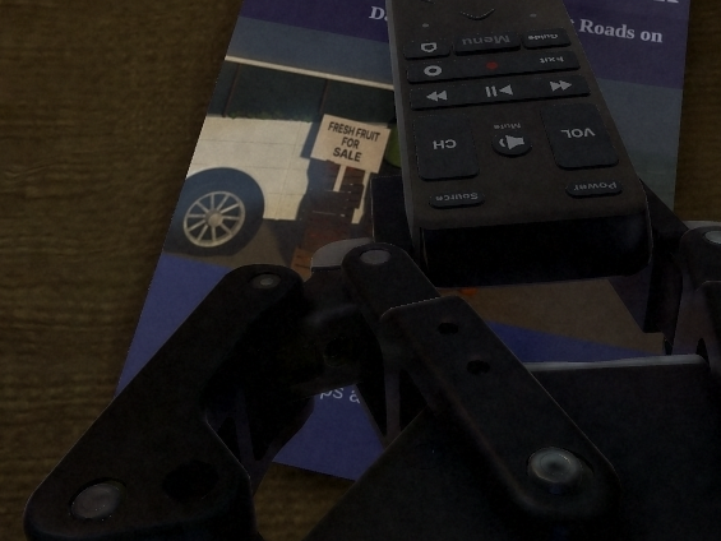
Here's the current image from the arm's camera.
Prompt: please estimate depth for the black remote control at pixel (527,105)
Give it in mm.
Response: 151

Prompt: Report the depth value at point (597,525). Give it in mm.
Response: 69

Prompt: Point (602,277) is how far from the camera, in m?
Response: 0.132

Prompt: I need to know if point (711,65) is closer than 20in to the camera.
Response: yep

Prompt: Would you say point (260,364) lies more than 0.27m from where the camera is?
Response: nope

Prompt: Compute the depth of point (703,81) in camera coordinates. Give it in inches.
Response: 10.3

